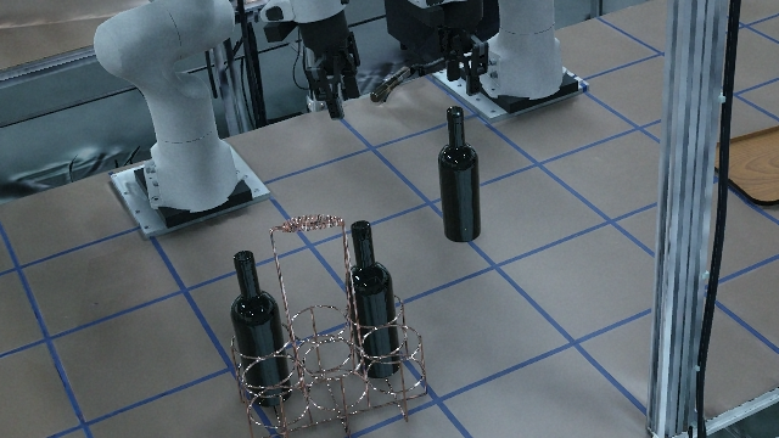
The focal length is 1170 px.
[INFO] the black wine bottle near (453,159) width (cm): 7
[INFO] depth of the copper wire wine basket (cm): 168
[INFO] estimated 3D distance, the copper wire wine basket near (360,349) to the black wine bottle near (453,159) (cm): 45
[INFO] sensor-to-black wine bottle near (453,159) distance (cm): 199
